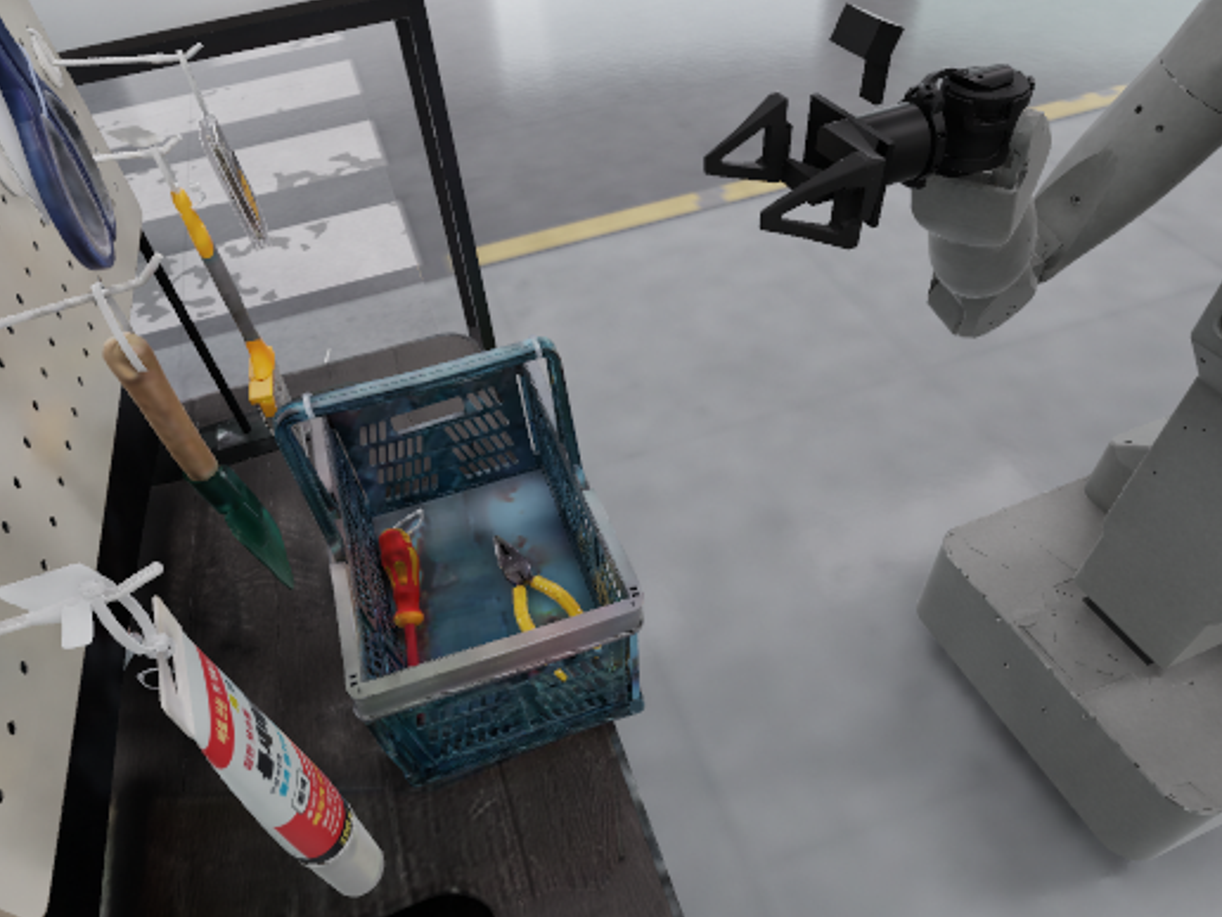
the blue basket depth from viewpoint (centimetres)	68.0
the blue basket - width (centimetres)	19.9
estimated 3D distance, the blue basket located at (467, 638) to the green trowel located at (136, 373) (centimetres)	37.6
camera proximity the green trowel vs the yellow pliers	green trowel
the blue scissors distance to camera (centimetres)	28.5
